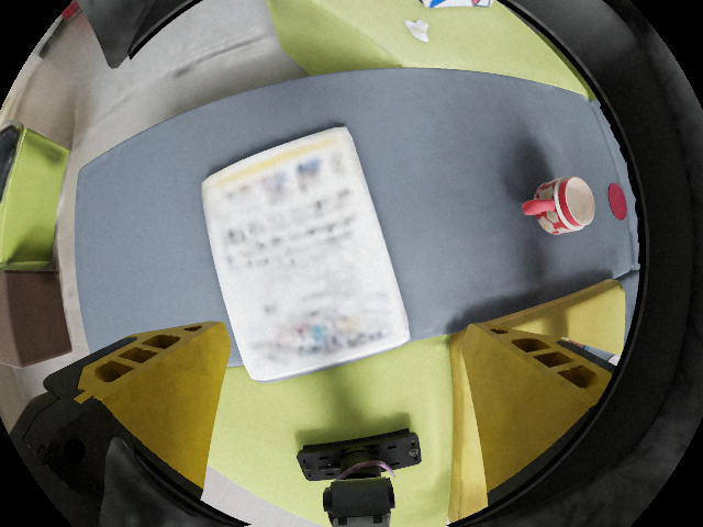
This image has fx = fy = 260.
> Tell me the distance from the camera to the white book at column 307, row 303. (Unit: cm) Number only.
36.1
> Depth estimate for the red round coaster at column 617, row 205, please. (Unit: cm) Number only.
38.1
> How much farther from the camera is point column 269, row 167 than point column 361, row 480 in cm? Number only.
10.9
